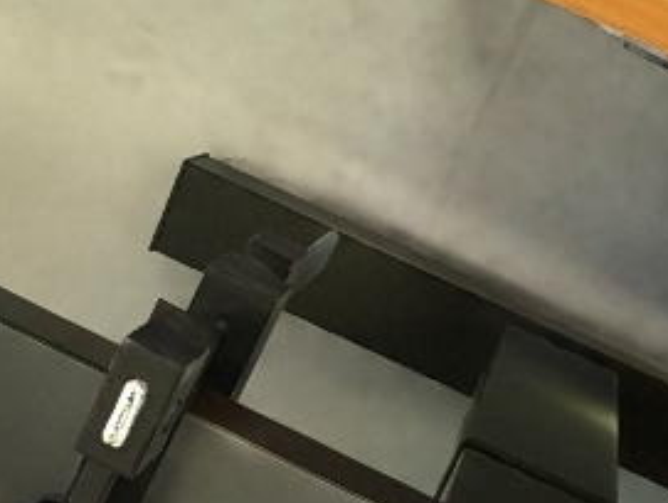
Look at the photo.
Distance of the spot at (x=407, y=341) from the lens?
105.9 centimeters.

How far off is the spot at (x=607, y=45) from whoever took this picture?
105.4 centimeters.

what is distance of the spot at (x=200, y=203) to the camera
107.3 centimeters.

Based on this photo, what's the distance between the spot at (x=607, y=45) and the spot at (x=200, y=203)?
31.7 centimeters.

In this picture, how far from the camera is the spot at (x=171, y=368)?
34.9 centimeters.

Which has more distance from the camera: the spot at (x=469, y=501) or the spot at (x=481, y=188)?
The spot at (x=481, y=188).

